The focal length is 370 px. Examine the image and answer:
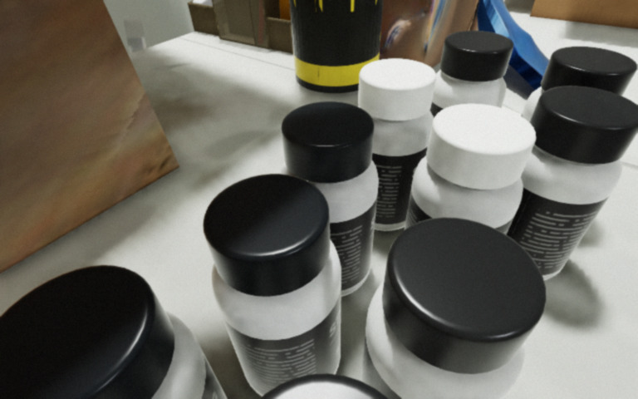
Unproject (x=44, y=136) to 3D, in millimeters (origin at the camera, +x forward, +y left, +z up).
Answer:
(218, 164, 38)

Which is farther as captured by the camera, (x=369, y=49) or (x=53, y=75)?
(x=369, y=49)

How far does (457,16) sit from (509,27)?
0.07 meters

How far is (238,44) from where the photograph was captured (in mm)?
535

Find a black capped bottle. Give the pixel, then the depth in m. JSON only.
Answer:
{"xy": [268, 216], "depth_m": 0.116}

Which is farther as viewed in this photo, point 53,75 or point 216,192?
point 216,192

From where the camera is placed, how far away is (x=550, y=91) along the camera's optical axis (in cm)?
17.3

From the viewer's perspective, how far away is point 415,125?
0.650 feet

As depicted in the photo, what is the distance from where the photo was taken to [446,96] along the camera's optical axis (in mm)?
237

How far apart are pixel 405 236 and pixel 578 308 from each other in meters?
0.15

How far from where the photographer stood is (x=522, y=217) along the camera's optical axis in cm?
18.7

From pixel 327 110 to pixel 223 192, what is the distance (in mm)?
67

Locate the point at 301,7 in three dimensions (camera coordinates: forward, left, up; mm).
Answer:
(357, 17, 187)

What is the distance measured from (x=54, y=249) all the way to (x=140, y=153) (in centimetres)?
8.6

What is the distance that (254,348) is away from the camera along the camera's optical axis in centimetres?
13.2

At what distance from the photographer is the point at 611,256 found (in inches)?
8.82

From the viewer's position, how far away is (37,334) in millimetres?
88

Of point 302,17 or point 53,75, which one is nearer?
point 53,75
